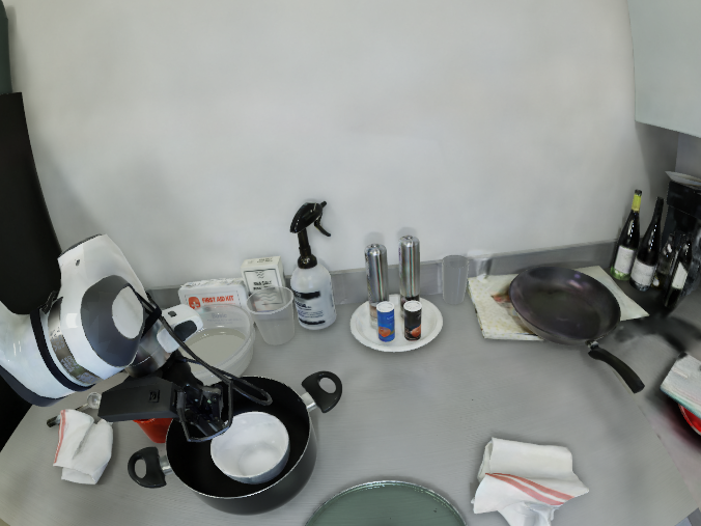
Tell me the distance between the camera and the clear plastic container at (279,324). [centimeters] 75.6 cm
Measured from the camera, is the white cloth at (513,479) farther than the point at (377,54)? nope
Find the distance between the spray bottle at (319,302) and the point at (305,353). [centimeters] 12.7 cm
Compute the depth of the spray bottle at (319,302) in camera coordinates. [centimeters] 79.6 cm
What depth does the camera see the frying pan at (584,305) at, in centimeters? 75.4 cm
